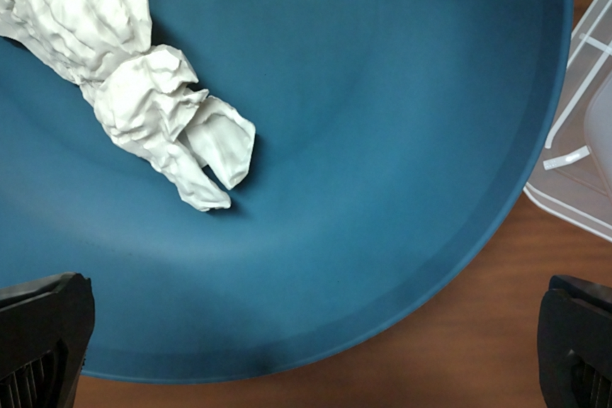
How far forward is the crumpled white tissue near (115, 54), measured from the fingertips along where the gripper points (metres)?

0.094 m.

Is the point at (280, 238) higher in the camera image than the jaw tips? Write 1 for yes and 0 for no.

1.

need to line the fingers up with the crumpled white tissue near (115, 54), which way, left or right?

Left.

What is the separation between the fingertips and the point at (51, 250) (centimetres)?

15.2 cm.

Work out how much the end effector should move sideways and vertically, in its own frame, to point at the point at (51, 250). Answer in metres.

0.083 m to the left, then 0.048 m down.

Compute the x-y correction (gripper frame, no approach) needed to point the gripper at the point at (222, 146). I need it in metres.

0.027 m to the left, then 0.012 m down.

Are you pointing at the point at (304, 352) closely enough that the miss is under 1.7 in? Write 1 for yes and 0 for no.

0

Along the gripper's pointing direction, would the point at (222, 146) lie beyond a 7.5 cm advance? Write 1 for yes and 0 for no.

1

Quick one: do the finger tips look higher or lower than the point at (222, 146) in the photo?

Lower.

